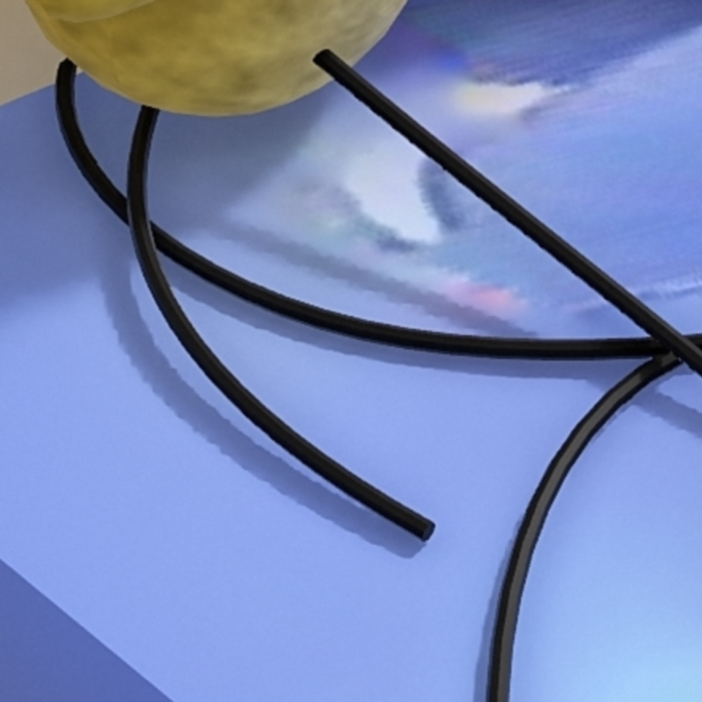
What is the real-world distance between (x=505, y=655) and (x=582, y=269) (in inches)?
3.77

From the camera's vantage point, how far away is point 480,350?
73.8cm

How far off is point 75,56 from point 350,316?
85mm

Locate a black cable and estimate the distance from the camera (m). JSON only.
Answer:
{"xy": [437, 345], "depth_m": 0.739}

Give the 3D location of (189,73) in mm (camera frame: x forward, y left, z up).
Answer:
(759, 34, 58)

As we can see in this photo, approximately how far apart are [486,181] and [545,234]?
18 mm

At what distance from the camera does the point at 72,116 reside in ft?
2.615

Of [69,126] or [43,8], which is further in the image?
[69,126]

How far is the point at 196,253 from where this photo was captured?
30.05 inches

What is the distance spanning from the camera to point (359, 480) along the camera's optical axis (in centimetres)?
71.2

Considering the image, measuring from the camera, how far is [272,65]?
0.761m

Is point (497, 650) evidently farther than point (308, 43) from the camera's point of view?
No

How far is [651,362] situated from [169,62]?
12.0 centimetres

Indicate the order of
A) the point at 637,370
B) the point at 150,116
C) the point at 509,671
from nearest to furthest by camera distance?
1. the point at 509,671
2. the point at 637,370
3. the point at 150,116

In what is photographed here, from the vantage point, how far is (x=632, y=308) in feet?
2.398

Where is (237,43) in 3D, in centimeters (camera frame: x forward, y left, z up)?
(75.1, 2.4, 6.4)

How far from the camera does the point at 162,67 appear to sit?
758mm

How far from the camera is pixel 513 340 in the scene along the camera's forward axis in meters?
0.737
